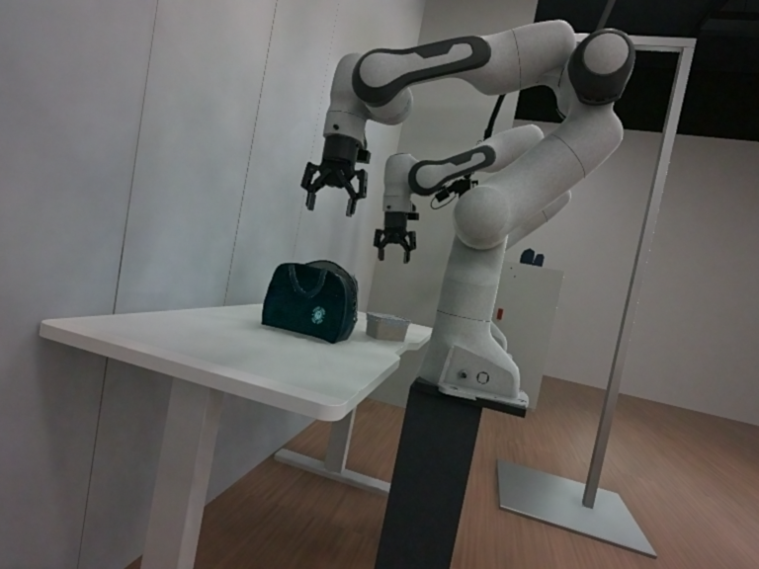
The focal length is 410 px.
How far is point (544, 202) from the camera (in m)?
0.775
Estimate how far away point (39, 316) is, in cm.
76.0
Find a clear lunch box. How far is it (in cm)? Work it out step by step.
Position in the image: (381, 333)
Edge pixels: (365, 328), (406, 334)
Size in pixels = √((406 − 365)² + (334 − 328)²) = 41 px
Real size ≈ 12.3 cm
Depth = focal length × real size ÷ size in pixels = 410 × 12.3 ÷ 41 = 123.0 cm
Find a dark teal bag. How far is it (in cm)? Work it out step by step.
Position in the image: (321, 299)
Edge pixels: (268, 285), (357, 309)
Size in pixels = √((357 − 268)² + (309 − 285)²) = 92 px
Real size ≈ 24.5 cm
Depth = focal length × real size ÷ size in pixels = 410 × 24.5 ÷ 92 = 109.2 cm
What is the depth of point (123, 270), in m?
0.914
